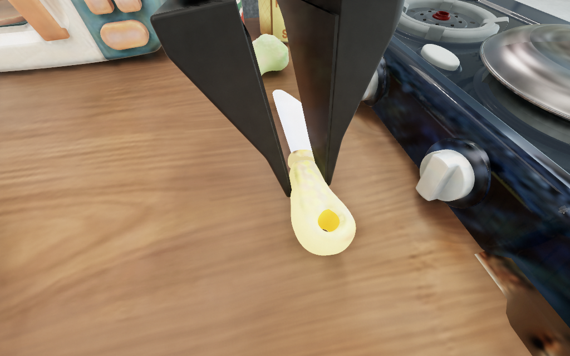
how far away is the yellow handled toy knife near 330,217 from the camera in this shot
Answer in cm.

Roughly 9.6 centimeters.

The white stove button near 440,56 is how far from the camera (cm)?

The white stove button near 440,56 sits about 13.9 centimeters away.

Which is farther from the spot the photo was taken from, the stove knob near 458,177 or the point at 146,132?

Farther: the point at 146,132

If I drew a straight line from the stove knob near 458,177 to the point at 467,238, how long would it be (cm)?

My estimate is 3.5 centimeters.

